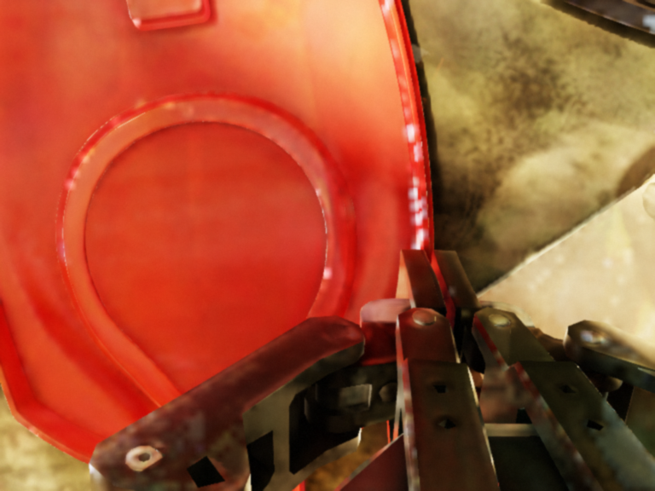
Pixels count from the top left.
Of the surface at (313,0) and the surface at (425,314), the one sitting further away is the surface at (313,0).
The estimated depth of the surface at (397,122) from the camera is 17.6 cm.
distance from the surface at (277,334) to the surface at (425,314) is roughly 6.9 cm
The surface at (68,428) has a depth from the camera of 17.8 cm.
